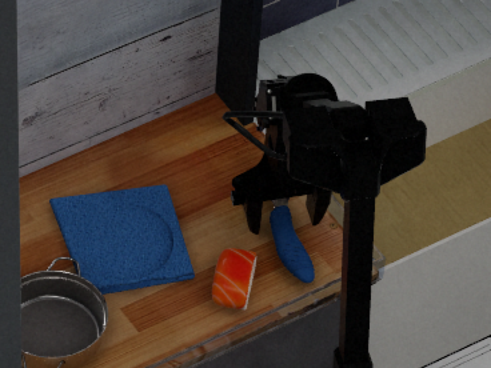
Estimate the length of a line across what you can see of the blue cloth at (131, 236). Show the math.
Physical size ≈ 10.7 cm
Endpoints: (66, 248), (179, 228)
Size in pixels = √((179 - 66)² + (248 - 228)²) = 115 px
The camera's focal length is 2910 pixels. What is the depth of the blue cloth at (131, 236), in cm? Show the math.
Distance from the camera = focal length · physical size / size in pixels = 2910 · 10.7 / 115 = 270.8 cm
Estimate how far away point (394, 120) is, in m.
2.280
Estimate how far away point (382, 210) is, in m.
2.832
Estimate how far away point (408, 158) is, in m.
2.280
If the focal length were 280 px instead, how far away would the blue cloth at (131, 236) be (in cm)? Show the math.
Distance from the camera = focal length · physical size / size in pixels = 280 · 10.7 / 115 = 26.1 cm
